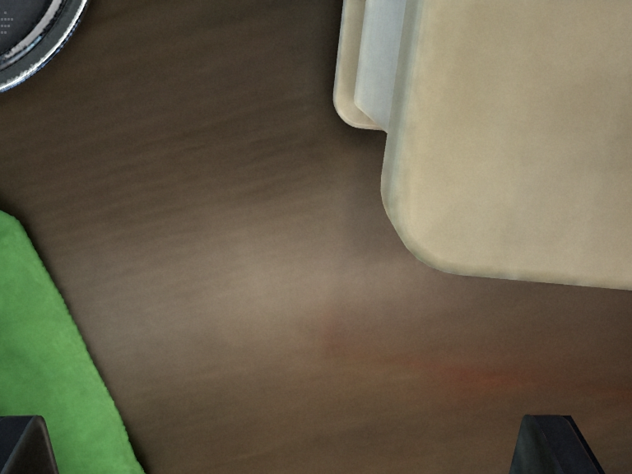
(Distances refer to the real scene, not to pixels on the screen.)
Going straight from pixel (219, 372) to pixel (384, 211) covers seven centimetres.
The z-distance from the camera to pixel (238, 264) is seventeen centimetres.
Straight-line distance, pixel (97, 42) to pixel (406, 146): thirteen centimetres.
